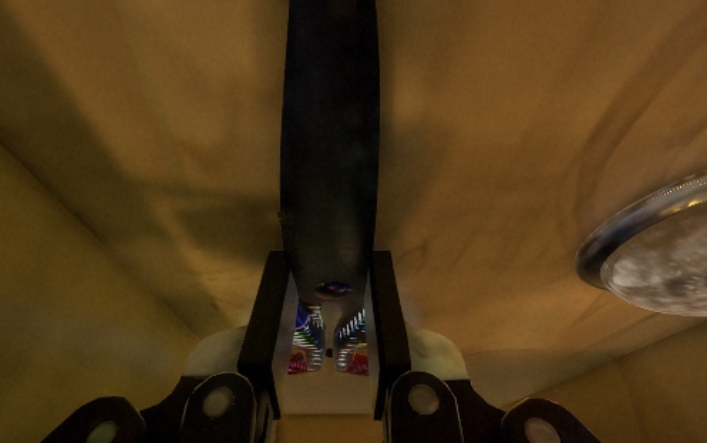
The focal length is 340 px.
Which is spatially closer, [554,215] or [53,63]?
[53,63]

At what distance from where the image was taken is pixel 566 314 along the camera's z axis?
0.158m

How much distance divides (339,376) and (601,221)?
0.207 meters

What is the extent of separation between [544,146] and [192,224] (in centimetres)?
9.1

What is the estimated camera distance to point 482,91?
0.064 metres

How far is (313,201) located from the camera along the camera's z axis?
0.067 meters

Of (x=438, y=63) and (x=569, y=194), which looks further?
(x=569, y=194)

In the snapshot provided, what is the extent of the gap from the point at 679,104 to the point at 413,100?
0.051 m

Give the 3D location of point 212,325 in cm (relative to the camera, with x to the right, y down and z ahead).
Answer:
(-6.7, 4.9, 16.4)

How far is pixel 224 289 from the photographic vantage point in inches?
5.19

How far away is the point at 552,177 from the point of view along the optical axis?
0.084m

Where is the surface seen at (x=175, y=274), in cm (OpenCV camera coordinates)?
(-6.3, 1.8, 12.1)

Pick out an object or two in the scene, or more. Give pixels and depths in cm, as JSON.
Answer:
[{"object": "skimmer", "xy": [697, 248], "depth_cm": 8.7}]

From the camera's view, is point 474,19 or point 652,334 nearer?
point 474,19

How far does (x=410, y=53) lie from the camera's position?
2.25 inches

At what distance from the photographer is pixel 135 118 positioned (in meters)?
0.066

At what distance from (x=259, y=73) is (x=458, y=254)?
0.270ft

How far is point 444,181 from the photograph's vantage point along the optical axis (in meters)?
0.084
